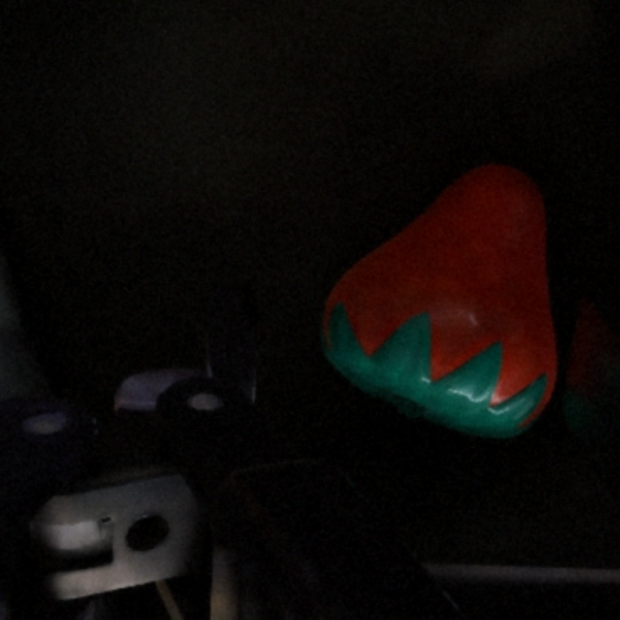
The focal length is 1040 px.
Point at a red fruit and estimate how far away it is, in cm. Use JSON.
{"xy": [470, 322], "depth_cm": 17.6}
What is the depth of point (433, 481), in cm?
21.5
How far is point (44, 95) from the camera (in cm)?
18.9
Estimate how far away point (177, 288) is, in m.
0.210
